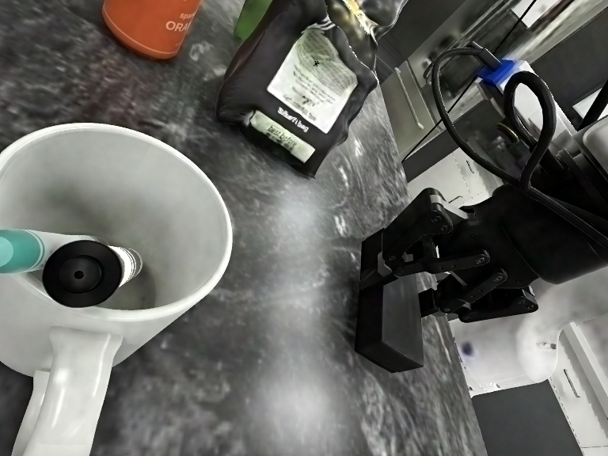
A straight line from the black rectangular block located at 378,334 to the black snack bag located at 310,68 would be 0.253 m long.
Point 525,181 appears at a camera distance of 0.179 m.
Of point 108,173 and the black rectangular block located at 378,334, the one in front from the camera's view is point 108,173.
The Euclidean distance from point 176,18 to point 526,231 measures 0.313 m.
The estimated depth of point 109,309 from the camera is 0.101 m.
